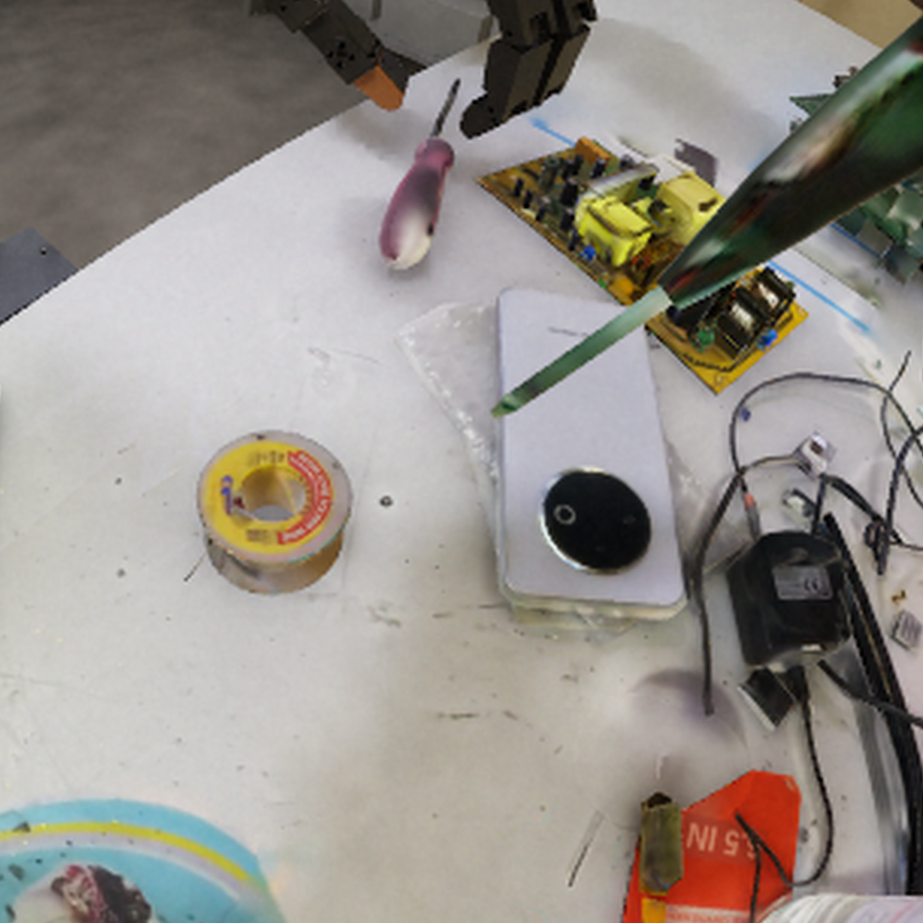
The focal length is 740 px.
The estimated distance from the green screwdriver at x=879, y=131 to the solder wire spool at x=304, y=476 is 22.4 centimetres.
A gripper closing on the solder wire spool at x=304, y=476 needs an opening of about 5.4 centimetres.
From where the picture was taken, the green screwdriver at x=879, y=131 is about 8.1 centimetres away.
